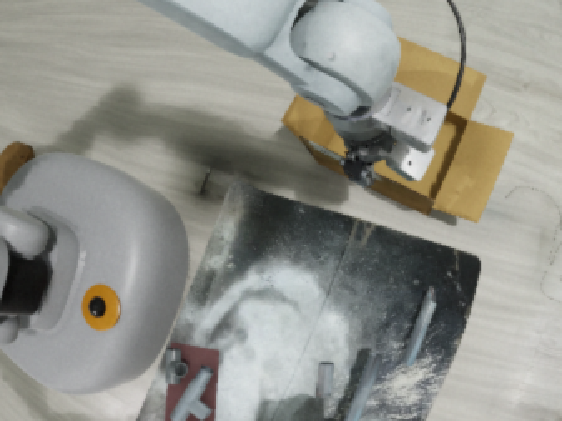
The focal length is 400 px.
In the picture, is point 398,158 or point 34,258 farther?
point 34,258

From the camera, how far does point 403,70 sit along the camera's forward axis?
811mm

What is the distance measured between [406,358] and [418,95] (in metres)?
0.402

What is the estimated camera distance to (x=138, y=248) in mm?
744

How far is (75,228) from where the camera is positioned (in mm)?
761

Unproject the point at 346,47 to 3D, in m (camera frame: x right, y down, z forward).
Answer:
(0.050, -0.116, 0.271)

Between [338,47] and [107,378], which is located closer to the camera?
[338,47]

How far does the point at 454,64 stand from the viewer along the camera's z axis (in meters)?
0.739

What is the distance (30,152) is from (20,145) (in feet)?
0.210

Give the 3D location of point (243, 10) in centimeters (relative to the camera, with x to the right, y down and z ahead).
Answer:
(-2.2, -12.9, 23.7)

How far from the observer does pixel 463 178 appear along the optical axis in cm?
76.4

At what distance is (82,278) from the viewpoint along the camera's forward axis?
2.426 feet

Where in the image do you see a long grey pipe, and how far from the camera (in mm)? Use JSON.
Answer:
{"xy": [361, 398], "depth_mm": 530}

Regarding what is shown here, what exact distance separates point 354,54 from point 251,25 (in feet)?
0.259

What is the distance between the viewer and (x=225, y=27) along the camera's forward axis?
0.241 metres

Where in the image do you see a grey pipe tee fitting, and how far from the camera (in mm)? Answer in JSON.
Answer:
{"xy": [207, 373], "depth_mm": 629}

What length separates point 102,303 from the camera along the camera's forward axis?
71.0 cm

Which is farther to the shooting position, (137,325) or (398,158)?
(137,325)

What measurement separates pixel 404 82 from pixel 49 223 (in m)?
0.809
